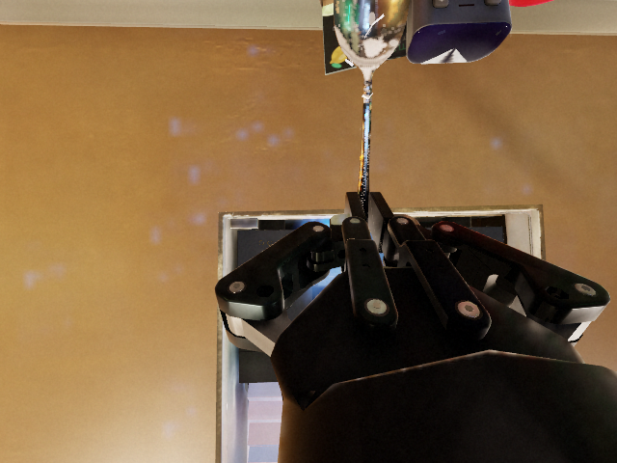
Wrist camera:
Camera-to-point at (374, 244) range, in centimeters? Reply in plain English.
The range from the camera to the point at (374, 244) is 10.0 centimeters.

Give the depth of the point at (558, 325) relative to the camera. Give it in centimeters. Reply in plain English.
The estimated depth of the point at (558, 325) from the camera is 8.3 centimeters.

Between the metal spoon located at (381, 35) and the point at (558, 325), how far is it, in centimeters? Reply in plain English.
The direct distance between the point at (558, 325) and the metal spoon located at (381, 35) works out to 16.9 centimeters.

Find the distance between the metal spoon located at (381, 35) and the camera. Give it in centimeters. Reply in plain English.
Relative to the camera, the metal spoon located at (381, 35) sits at a depth of 15.8 centimeters.

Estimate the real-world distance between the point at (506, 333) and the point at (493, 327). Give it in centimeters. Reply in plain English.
The Euclidean distance from the point at (506, 333) to the point at (493, 327) measures 0.3 centimeters.

